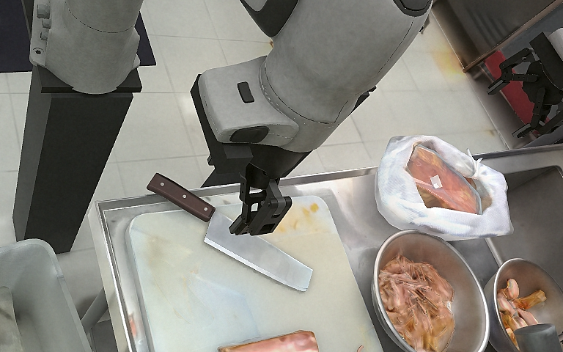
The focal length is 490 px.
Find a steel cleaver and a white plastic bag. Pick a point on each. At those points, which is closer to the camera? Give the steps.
Steel cleaver: pixel (219, 231), depth ≈ 82.3 cm
White plastic bag: pixel (395, 174), depth ≈ 99.5 cm
Depths: 82.3 < 99.5
Closer: steel cleaver
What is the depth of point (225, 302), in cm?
77.8
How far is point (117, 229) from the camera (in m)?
0.780
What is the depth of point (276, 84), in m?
0.402
